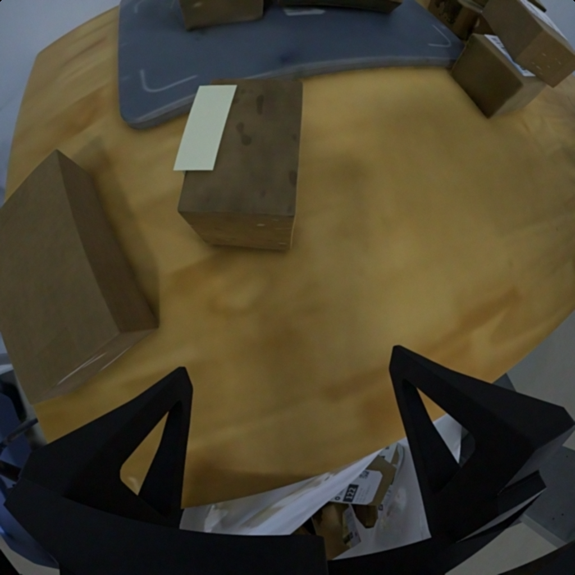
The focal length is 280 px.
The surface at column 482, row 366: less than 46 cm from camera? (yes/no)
yes
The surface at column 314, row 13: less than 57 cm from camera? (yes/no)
yes
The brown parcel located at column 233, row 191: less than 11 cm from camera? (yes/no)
no
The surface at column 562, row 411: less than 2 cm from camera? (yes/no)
no
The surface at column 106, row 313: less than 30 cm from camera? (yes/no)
yes
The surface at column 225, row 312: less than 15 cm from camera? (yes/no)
no
